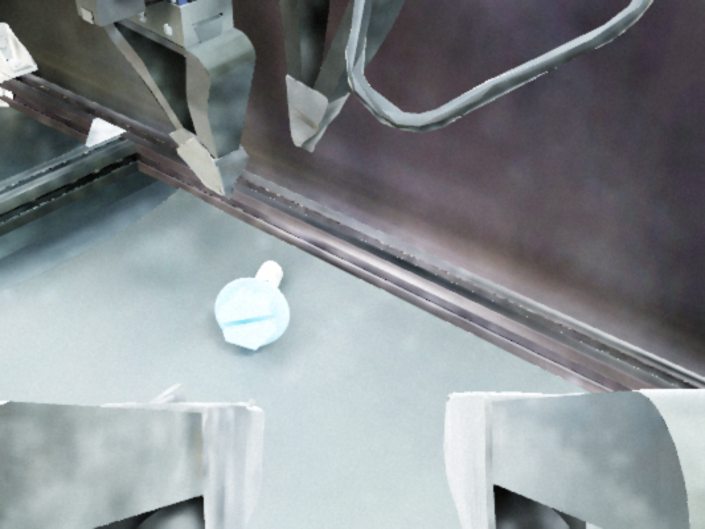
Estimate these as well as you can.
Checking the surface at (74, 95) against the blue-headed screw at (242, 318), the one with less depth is the blue-headed screw at (242, 318).
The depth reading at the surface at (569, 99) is 32.7 centimetres.
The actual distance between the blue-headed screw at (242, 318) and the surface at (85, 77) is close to 27.4 centimetres.
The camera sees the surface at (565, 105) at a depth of 33.0 centimetres.
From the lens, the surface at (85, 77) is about 55.0 centimetres away.
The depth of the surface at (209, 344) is 37.9 centimetres.
